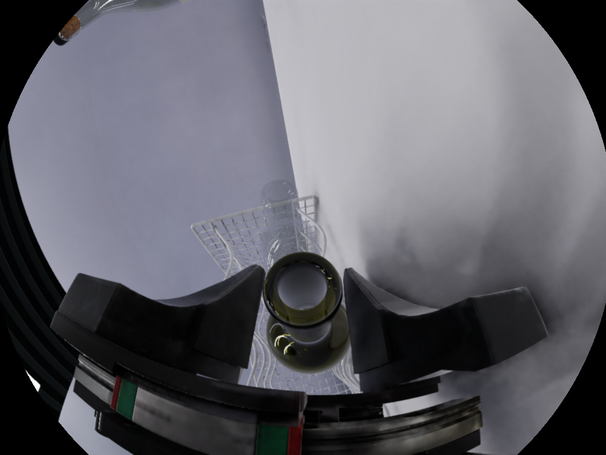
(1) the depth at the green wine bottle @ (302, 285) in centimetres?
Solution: 10.3
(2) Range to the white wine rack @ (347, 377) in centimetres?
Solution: 16.9
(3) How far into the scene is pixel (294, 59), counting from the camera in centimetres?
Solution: 18.1
